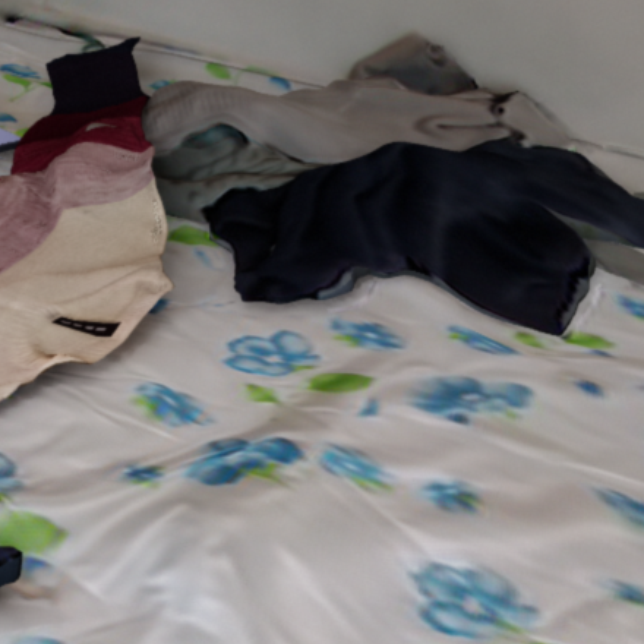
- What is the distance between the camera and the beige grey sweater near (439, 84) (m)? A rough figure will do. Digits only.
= 2.0
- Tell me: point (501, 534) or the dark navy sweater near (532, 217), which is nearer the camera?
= point (501, 534)
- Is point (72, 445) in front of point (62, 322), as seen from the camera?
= Yes.
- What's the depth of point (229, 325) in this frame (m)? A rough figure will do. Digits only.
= 1.4
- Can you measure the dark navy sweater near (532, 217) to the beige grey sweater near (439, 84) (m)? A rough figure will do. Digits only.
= 0.5
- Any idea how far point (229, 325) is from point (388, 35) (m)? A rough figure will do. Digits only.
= 0.8
